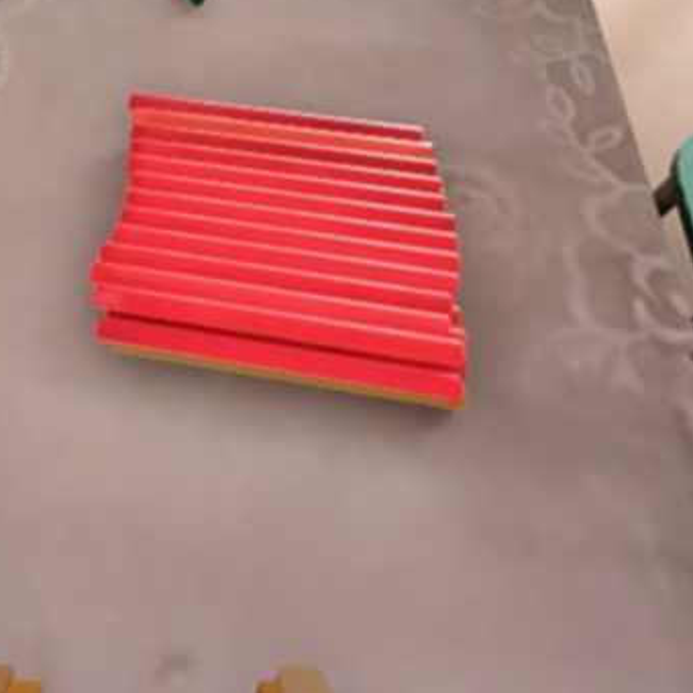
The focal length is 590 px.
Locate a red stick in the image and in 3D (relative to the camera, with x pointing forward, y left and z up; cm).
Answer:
[302, 325], at (12.0, 1.2, 0.7)

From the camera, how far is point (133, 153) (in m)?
0.13

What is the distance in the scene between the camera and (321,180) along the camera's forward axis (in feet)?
0.44

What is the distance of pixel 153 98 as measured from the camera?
0.14m

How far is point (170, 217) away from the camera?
0.12 meters

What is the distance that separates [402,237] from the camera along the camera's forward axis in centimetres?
13.4

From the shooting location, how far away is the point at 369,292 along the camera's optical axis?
127 millimetres

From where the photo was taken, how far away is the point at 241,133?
137mm
